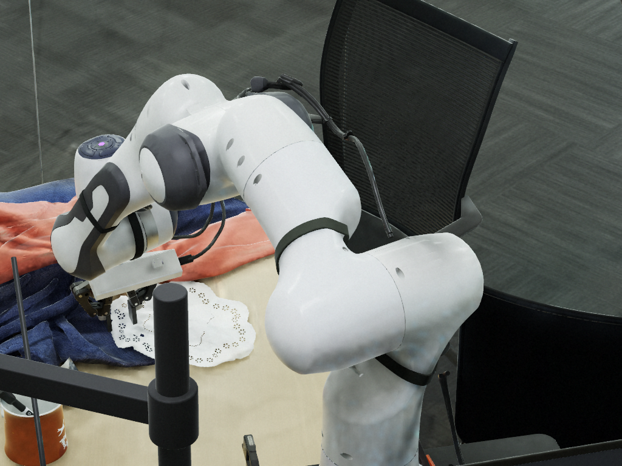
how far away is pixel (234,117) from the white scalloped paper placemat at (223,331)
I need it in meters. 0.8
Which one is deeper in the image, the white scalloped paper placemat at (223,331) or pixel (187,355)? white scalloped paper placemat at (223,331)
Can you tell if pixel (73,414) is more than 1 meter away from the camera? yep
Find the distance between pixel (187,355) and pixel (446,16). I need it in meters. 2.0
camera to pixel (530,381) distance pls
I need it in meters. 2.7
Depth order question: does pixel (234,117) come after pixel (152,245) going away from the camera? nope
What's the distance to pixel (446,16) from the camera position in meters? 3.3
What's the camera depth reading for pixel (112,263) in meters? 2.4
